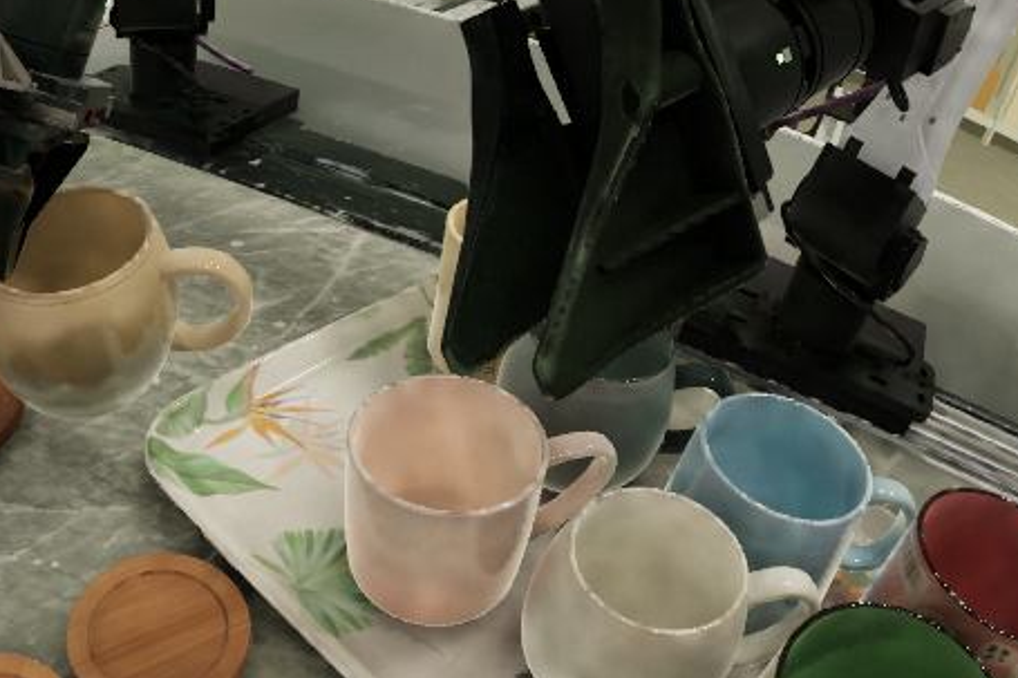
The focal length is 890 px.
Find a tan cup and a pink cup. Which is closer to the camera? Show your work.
Tan cup: pixel (95, 305), depth ≈ 33.0 cm
Pink cup: pixel (453, 444), depth ≈ 43.5 cm
Compare the depths: 33.0 < 43.5
Closer to the camera: tan cup
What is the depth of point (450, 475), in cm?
44.9
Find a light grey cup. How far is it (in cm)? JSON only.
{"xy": [638, 638], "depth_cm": 33.6}
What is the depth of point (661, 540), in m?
0.422
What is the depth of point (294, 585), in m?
0.410
